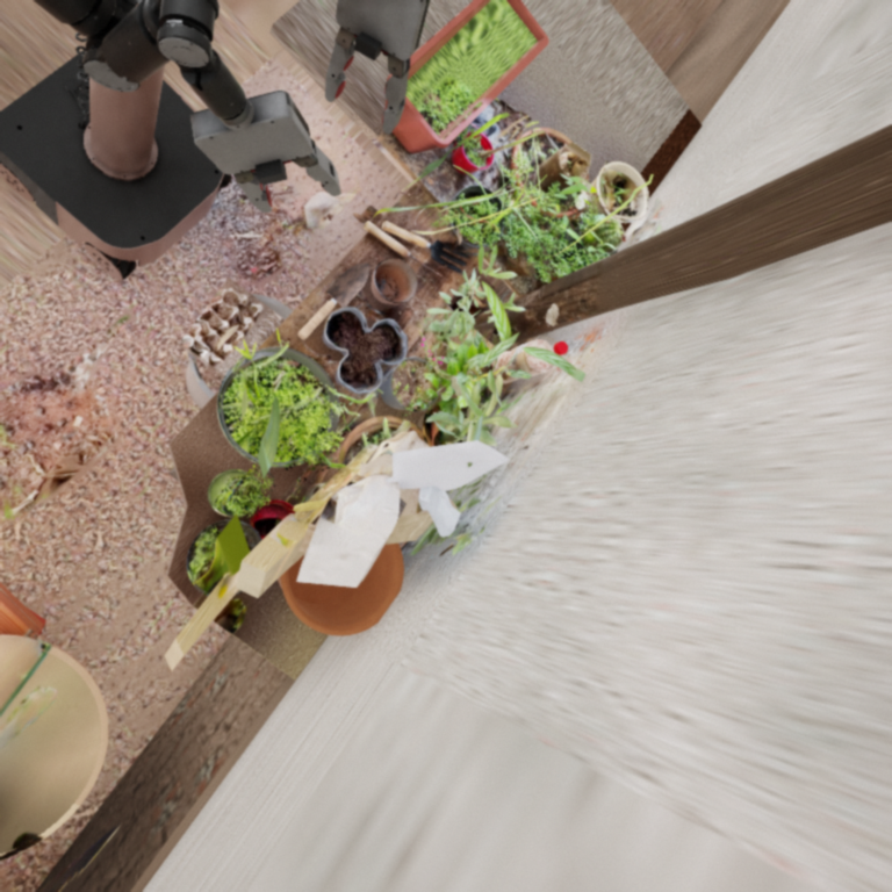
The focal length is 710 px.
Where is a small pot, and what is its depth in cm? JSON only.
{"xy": [242, 491], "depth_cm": 151.1}
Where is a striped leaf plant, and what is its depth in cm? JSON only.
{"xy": [497, 314], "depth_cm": 162.1}
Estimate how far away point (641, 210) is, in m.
2.081
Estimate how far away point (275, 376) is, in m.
1.568
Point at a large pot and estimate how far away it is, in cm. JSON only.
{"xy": [301, 403], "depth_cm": 157.8}
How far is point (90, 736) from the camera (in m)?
1.683
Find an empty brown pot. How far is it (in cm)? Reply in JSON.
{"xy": [390, 282], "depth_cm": 180.3}
